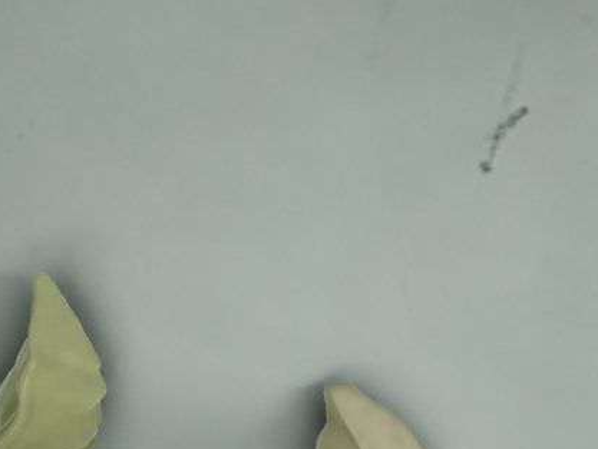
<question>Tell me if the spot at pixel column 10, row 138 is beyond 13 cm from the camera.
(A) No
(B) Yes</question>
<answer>(B)</answer>
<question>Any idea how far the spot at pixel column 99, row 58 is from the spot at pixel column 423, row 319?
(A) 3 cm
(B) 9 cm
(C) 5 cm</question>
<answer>(B)</answer>
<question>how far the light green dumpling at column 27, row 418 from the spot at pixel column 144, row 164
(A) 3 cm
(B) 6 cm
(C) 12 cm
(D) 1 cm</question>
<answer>(B)</answer>
